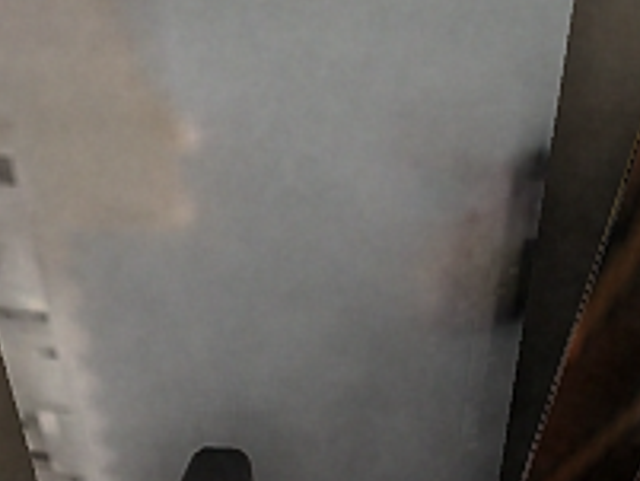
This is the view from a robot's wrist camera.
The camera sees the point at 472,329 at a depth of 0.104 m.
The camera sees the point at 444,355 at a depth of 0.107 m.
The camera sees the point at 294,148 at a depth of 0.089 m.
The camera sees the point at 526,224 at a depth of 0.096 m.
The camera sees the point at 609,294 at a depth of 0.076 m.
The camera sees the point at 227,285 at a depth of 0.100 m.
